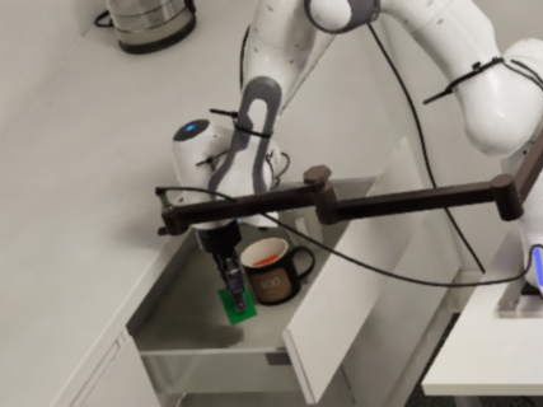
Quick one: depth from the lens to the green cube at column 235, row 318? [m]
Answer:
4.48 metres
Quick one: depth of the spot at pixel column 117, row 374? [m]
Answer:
4.37 metres
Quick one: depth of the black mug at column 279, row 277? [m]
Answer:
4.58 metres
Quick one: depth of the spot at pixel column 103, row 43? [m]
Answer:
5.33 metres
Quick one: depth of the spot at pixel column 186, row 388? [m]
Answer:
4.48 metres
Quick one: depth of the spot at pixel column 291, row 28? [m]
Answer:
4.14 metres
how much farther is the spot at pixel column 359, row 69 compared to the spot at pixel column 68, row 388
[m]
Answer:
1.01 metres
